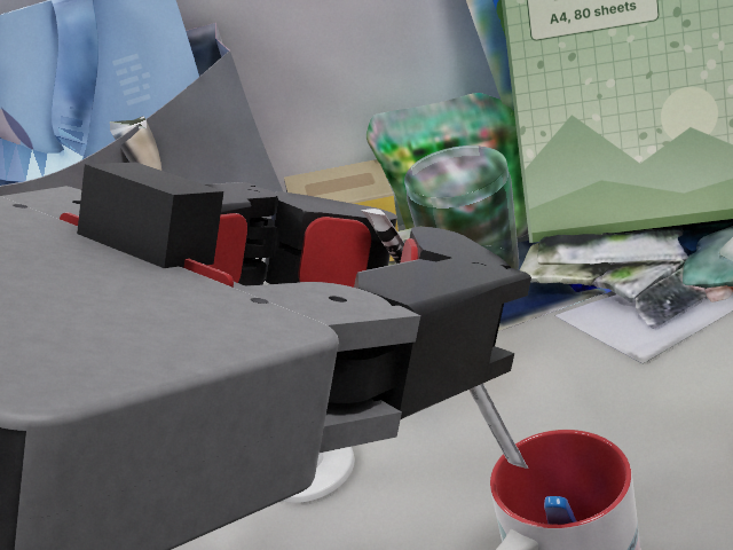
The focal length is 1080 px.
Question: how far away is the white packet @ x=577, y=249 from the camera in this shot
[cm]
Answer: 94.3 cm

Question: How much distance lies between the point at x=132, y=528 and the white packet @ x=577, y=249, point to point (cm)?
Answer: 74.2 cm

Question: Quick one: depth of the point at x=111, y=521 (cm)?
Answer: 23.7 cm

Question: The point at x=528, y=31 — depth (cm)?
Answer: 94.4 cm

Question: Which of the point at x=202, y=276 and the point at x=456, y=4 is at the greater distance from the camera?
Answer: the point at x=456, y=4

